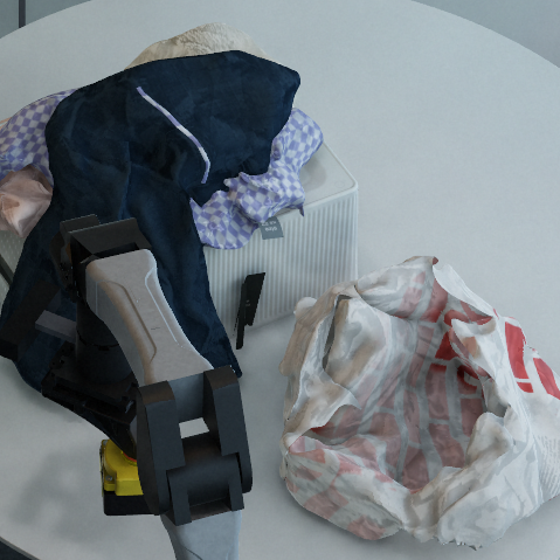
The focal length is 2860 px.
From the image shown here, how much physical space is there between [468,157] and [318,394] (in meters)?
0.504

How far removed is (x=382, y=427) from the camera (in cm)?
307.9

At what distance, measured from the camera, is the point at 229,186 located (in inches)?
120.71

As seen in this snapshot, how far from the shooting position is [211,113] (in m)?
3.045

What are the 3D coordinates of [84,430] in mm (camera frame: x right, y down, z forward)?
(-211, 163, 3094)

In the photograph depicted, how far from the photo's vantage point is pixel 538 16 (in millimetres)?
4157

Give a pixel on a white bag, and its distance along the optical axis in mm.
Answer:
(514, 437), 2948 mm

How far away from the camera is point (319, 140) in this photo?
3.145 meters

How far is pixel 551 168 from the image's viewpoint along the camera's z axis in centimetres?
341.8

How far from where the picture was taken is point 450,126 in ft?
11.341

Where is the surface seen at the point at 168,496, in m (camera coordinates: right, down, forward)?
(-0.099, 0.193, 2.558)

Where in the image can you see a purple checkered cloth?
(220,215)

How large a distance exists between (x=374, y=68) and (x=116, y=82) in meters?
0.565

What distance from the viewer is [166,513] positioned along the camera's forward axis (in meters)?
2.591
